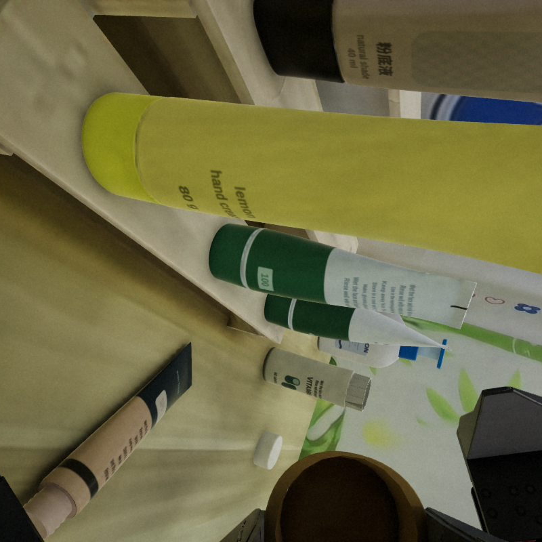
The estimated length of the white container at (337,388) is 11.4 cm.
The z-distance from the camera to the yellow tube at (479,200) is 10.9 cm.
The estimated width of the white container at (337,388) is 3.6 cm.
The distance of the foundation tube at (127,425) from the white container at (337,388) is about 23.4 cm.
